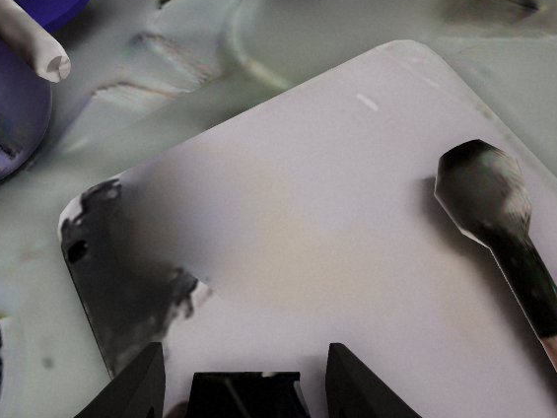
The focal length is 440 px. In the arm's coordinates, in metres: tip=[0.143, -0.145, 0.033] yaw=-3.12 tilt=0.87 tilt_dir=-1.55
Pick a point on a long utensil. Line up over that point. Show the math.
Long utensil: at (496, 202)
Going straight down, the gripper lands at: (244, 364)
Gap right in the image ≈ 0.064 m
Gap up in the image ≈ 0.039 m
Image right, in the arm's axes = (cos(yaw), sin(yaw)) = (cos(-3.12), sin(-3.12)) = (-1.000, -0.022)
Image up, in the arm's axes = (-sin(yaw), cos(yaw)) = (0.022, -1.000)
Move = gap right * image right + gap up * image up = 0.064 * (-1.000, -0.022) + 0.039 * (0.022, -1.000) = (-0.063, -0.040) m
New position = tip + move = (0.143, -0.145) + (-0.063, -0.040) = (0.080, -0.185) m
Length of the move = sqrt((-0.063)^2 + (-0.040)^2) = 0.075 m
Lined up already (within 0.02 m)? 0.075 >= 0.02, so no
